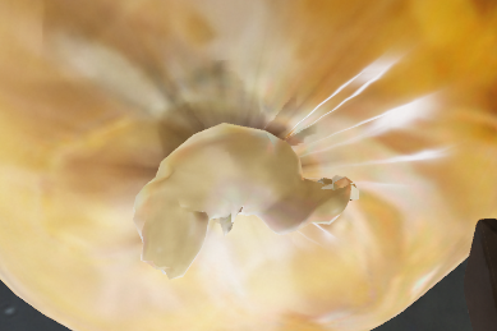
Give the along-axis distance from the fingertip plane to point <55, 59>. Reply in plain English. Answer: Estimated 3.6 cm.
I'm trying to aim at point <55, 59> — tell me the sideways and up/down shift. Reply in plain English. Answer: Adjust 3.0 cm to the left and 1.4 cm up.
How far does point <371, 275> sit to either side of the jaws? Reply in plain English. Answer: 3.2 cm to the right, approximately.
